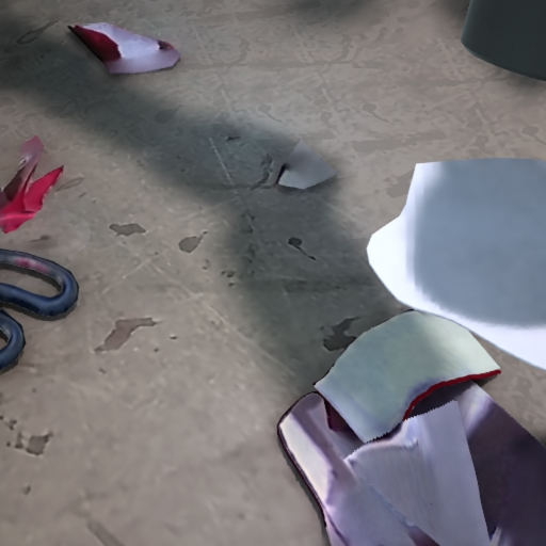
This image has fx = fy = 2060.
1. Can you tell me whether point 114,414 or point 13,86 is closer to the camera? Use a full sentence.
In the depth comparison of point 114,414 and point 13,86, the closer one is point 114,414.
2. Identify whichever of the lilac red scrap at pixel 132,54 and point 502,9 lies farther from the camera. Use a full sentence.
When the lilac red scrap at pixel 132,54 and point 502,9 are compared by camera distance, the farther is the lilac red scrap at pixel 132,54.
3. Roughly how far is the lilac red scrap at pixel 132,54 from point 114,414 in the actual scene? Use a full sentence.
The distance from the lilac red scrap at pixel 132,54 to point 114,414 is 0.300m.
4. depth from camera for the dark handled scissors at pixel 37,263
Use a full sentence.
Looking through the camera, the dark handled scissors at pixel 37,263 are about 1.245m away.
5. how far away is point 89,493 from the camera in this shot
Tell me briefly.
Point 89,493 has a depth from the camera of 1.140m.
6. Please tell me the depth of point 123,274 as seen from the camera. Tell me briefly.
Looking through the camera, point 123,274 is about 1.247m away.
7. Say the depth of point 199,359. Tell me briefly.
Along the camera's viewing axis, point 199,359 is 1.199m out.
